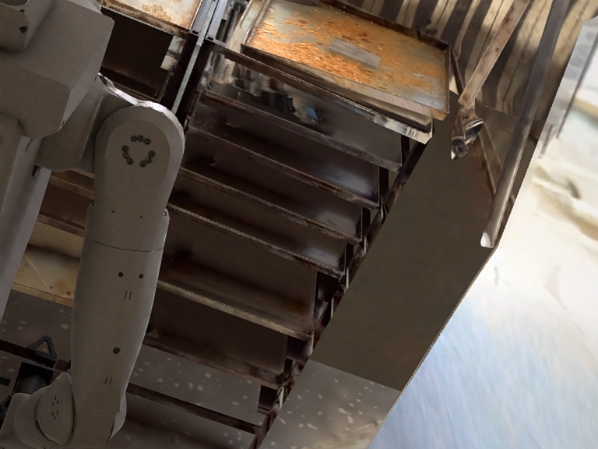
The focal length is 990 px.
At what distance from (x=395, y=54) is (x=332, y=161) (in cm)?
28.9

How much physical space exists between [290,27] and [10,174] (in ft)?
3.84

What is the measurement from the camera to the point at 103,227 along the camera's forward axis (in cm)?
136.9

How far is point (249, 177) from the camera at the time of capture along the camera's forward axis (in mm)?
2313

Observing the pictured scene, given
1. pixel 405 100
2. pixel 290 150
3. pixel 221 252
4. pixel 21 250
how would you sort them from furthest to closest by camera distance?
pixel 221 252 → pixel 290 150 → pixel 405 100 → pixel 21 250

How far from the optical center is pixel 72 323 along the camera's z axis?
4.682ft

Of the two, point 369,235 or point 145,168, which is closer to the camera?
point 145,168

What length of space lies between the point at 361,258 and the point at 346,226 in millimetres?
83

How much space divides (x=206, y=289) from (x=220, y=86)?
0.53 metres

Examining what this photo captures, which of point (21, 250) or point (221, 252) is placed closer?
point (21, 250)

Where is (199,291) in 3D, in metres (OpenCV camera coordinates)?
(-0.241, 0.161, 2.399)

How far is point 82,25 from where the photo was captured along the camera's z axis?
117.6 centimetres

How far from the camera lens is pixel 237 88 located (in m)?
2.18

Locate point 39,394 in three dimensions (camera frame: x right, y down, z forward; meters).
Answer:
(-0.425, 0.277, 1.620)

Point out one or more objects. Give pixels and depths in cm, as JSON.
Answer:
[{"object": "crumb tray", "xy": [398, 73], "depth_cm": 221.6}]

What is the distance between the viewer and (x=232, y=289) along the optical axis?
2452 millimetres

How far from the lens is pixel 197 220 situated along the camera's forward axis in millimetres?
2254

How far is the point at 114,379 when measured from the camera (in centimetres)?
143.3
